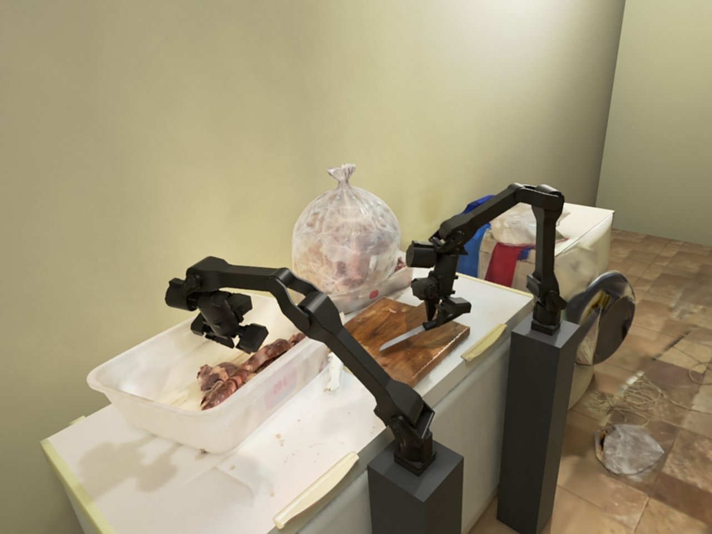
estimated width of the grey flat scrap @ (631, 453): 0.8ft
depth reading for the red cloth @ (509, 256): 6.0ft
